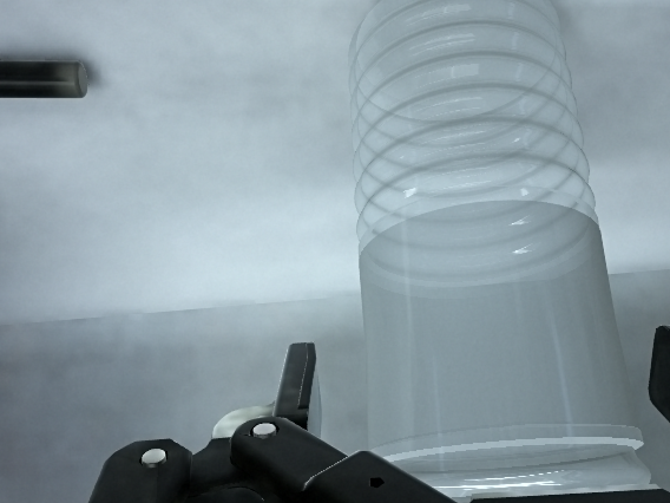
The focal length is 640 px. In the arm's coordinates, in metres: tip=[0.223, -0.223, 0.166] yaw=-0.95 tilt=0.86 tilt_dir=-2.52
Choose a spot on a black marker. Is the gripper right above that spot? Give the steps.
Black marker: pixel (56, 79)
Where the gripper would land: (444, 61)
Gap right in the image ≈ -0.124 m
Gap up in the image ≈ 0.006 m (as if seen from straight overhead; perspective puts the point's pixel below the landing spot)
Image right, in the arm's axes = (cos(yaw), sin(yaw)) = (cos(-0.95), sin(-0.95)) = (0.582, -0.813)
Image up, in the arm's axes = (-sin(yaw), cos(yaw)) = (0.813, 0.582)
Move = gap right × image right + gap up × image up = -0.124 × (0.582, -0.813) + 0.006 × (0.813, 0.582) = (-0.067, 0.104) m
Target = tip + move = (0.223, -0.223) + (-0.067, 0.104) = (0.156, -0.119) m
Length of the move = √((-0.067)² + 0.104²) = 0.124 m
Lined up (within 0.02 m)? 0.124 ≥ 0.02, so no
